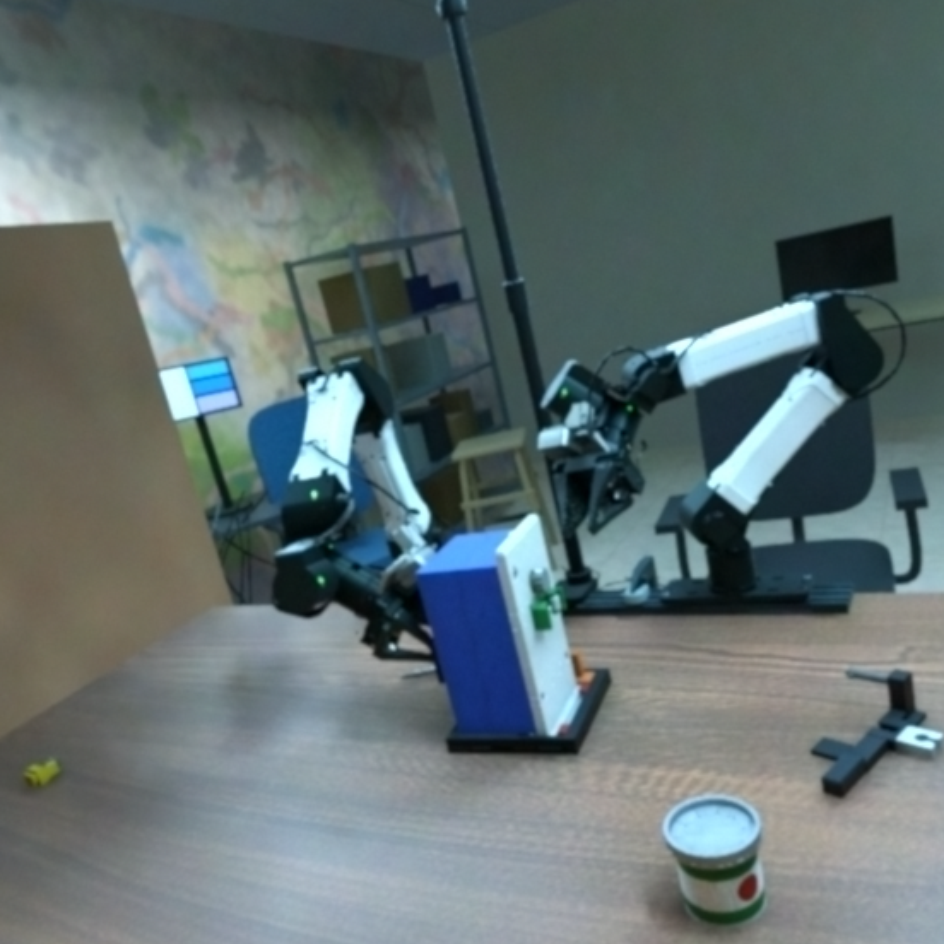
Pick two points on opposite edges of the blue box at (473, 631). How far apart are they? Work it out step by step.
Actual size ~ 22.8 cm
Edges: (463, 535), (485, 733)
Apparent size = sqrt((485 - 463)**2 + (733 - 535)**2) = 199 px
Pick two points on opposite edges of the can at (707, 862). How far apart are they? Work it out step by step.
Actual size ~ 6.1 cm
Edges: (677, 864), (759, 859)
Apparent size = sqrt((759 - 677)**2 + (864 - 859)**2) = 82 px
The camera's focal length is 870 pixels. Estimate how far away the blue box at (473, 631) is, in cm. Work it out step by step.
Distance from the camera = focal length * actual size / apparent size = 870 * 22.8 / 199 = 99.7 cm
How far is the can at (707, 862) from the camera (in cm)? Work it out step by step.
Distance from the camera = focal length * actual size / apparent size = 870 * 6.1 / 82 = 64.7 cm
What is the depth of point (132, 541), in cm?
161.4
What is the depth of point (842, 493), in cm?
242.9
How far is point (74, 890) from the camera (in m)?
0.921
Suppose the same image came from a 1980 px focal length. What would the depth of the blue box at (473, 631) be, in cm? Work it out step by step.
Distance from the camera = focal length * actual size / apparent size = 1980 * 22.8 / 199 = 226.9 cm
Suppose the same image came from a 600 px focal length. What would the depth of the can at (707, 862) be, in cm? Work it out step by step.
Distance from the camera = focal length * actual size / apparent size = 600 * 6.1 / 82 = 44.6 cm
